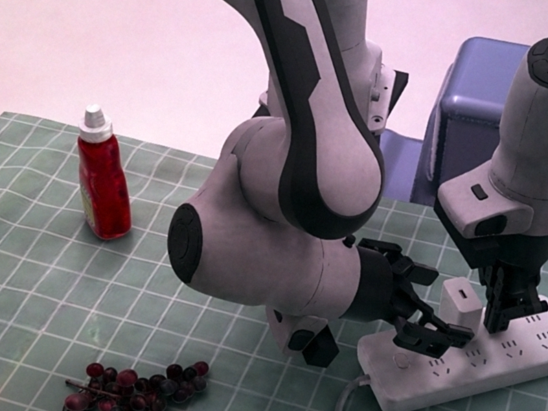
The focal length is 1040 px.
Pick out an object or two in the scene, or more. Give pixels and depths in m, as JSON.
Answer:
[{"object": "power strip cable", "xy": [350, 387], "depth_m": 1.098}]

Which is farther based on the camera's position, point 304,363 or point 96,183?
point 96,183

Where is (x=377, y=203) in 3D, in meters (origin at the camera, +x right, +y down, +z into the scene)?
(0.089, -0.001, 0.898)

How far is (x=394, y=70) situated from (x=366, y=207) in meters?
0.696

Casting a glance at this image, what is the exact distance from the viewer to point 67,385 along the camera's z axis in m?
1.118

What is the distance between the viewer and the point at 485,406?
109.7 centimetres

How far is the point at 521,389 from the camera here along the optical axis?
111.4 cm

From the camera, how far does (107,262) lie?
1259mm

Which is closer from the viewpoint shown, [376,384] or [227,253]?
[227,253]

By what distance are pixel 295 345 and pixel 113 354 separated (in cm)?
23.2

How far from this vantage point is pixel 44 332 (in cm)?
117.4

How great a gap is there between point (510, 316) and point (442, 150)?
48.3 centimetres

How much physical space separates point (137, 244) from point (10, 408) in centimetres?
27.3

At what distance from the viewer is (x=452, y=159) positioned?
1.515m

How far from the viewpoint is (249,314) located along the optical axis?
1195 millimetres

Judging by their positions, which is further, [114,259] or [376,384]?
[114,259]

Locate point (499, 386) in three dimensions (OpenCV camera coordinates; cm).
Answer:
(24.1, 19.2, 110.8)

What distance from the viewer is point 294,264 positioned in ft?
3.142
